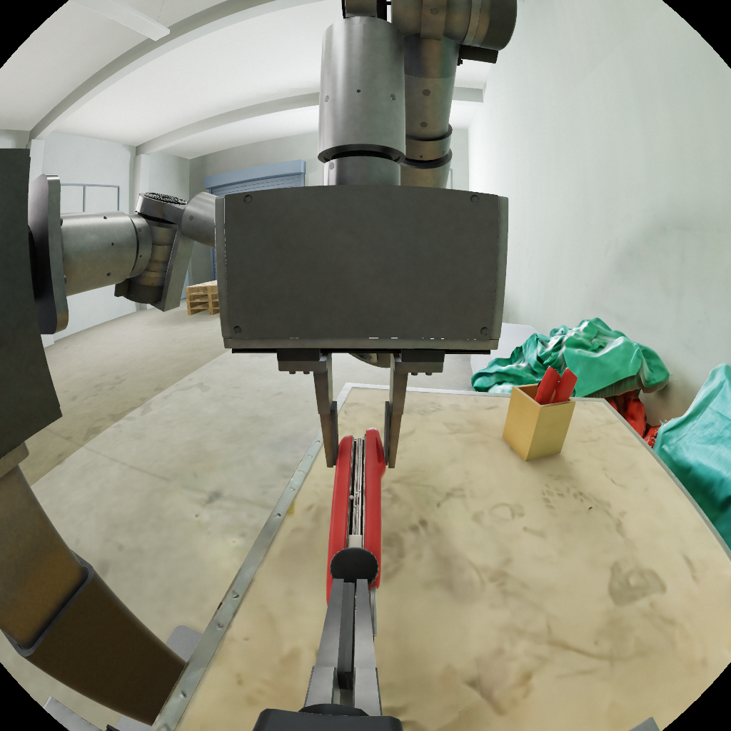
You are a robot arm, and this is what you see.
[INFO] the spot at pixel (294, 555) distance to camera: 0.313 metres
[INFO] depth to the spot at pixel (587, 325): 1.068 metres
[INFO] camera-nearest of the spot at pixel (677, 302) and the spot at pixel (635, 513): the spot at pixel (635, 513)
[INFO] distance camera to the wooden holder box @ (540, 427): 0.442 metres
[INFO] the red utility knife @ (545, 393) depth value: 0.438 metres
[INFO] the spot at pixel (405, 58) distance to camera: 0.143 metres
